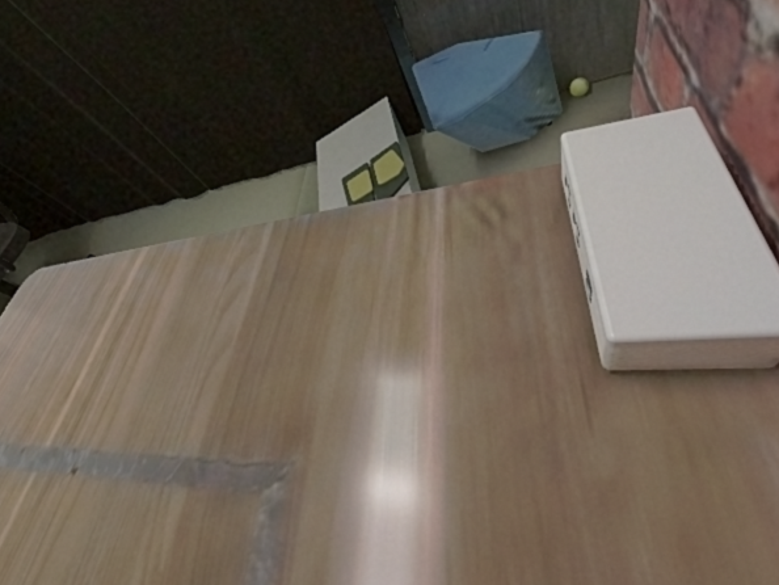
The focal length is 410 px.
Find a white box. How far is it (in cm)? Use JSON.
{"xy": [659, 268], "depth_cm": 19.1}
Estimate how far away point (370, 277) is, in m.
0.316
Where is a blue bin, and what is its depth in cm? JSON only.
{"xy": [487, 92], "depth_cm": 118.0}
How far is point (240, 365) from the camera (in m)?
0.318
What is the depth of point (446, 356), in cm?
25.7
